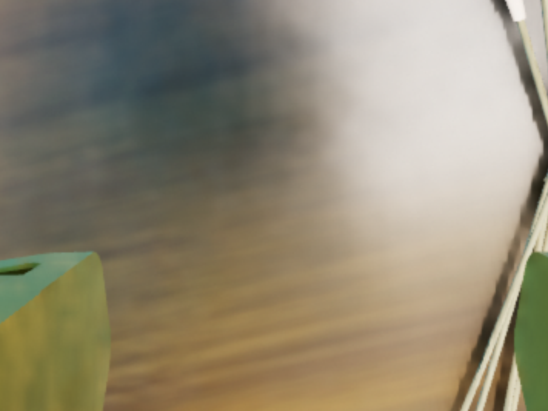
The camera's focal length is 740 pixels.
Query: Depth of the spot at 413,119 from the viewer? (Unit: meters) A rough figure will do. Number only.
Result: 0.20
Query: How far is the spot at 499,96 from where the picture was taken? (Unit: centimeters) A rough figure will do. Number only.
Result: 20
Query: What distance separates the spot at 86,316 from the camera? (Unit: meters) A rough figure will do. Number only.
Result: 0.08
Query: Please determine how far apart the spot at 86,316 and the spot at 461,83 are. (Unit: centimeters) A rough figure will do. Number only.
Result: 15
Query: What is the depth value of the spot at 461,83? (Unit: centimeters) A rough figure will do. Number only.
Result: 20
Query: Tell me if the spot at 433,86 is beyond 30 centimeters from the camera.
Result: No.
